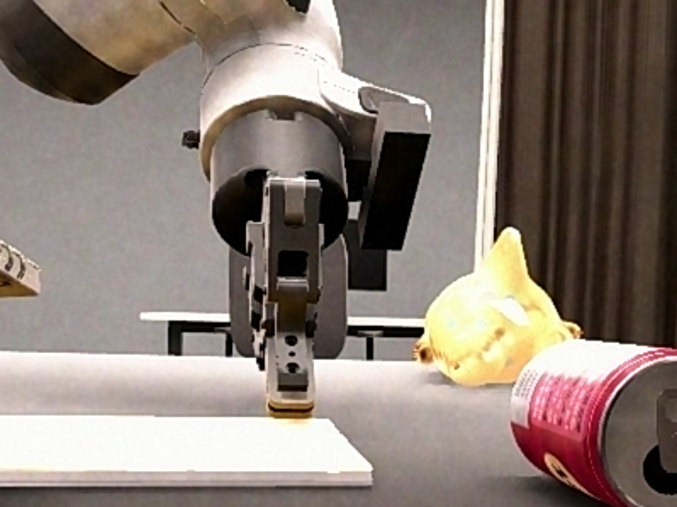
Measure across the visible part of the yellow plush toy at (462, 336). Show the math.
True size ≈ 12.3 cm
Edges: (421, 364), (538, 286)
Apparent size = √((538 - 421)² + (364 - 286)²) = 141 px
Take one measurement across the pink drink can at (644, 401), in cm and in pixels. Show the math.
True size ≈ 4.9 cm
Edges: (598, 498), (670, 349)
Apparent size = √((670 - 598)² + (498 - 349)²) = 165 px
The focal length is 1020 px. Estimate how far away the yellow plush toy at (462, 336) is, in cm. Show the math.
Distance = focal length · true size / apparent size = 1020 · 12.3 / 141 = 89.0 cm
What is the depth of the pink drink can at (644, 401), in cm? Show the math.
Distance = focal length · true size / apparent size = 1020 · 4.9 / 165 = 30.3 cm
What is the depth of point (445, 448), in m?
0.46
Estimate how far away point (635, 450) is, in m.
0.30
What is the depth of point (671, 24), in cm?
116.5
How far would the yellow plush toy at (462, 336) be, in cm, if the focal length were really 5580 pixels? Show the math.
Distance = focal length · true size / apparent size = 5580 · 12.3 / 141 = 486.8 cm
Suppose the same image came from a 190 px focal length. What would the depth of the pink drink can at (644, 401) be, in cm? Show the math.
Distance = focal length · true size / apparent size = 190 · 4.9 / 165 = 5.6 cm
